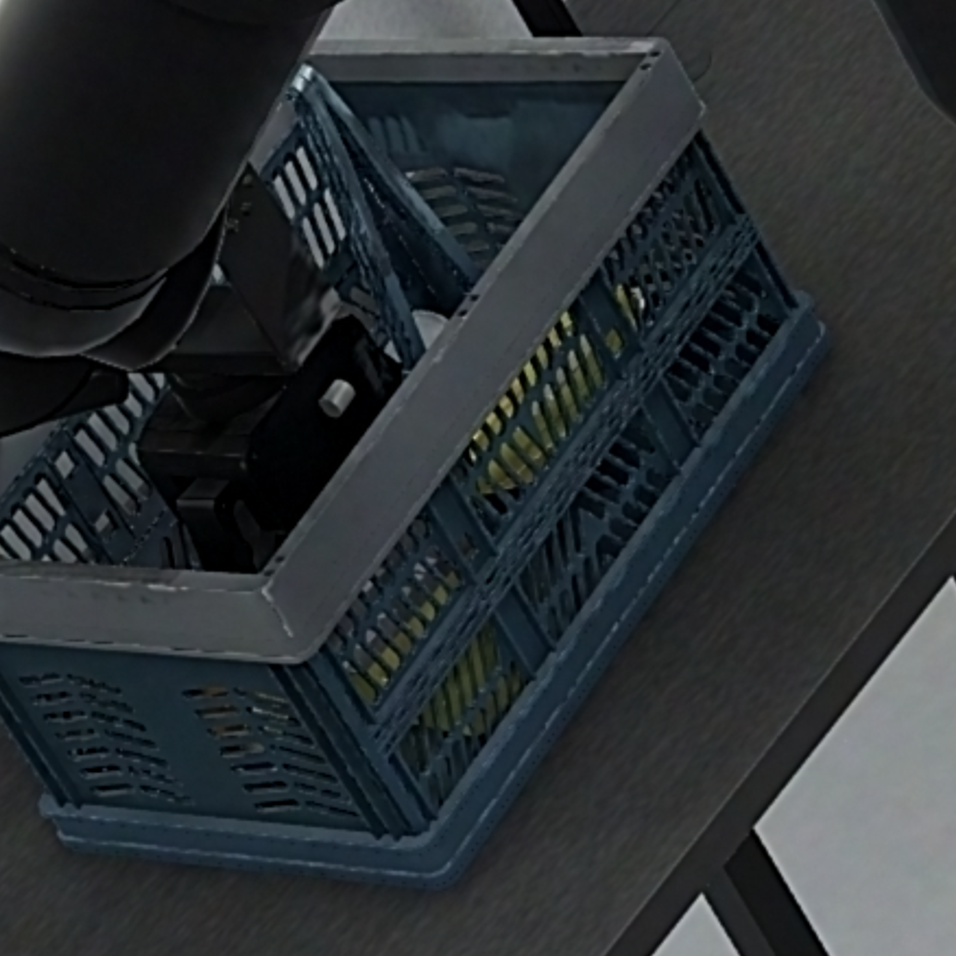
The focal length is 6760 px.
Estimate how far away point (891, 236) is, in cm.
261.8
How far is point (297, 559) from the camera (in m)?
2.358
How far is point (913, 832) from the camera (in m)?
3.755
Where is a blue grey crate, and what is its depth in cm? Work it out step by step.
Position in the image: (407, 112)
Opposite edges: (59, 837), (700, 101)
Apparent size = √((700 − 59)² + (837 − 101)²) = 976 px
Actual size ≈ 36.5 cm
Depth = focal length × actual size ÷ apparent size = 6760 × 36.5 ÷ 976 = 252.8 cm
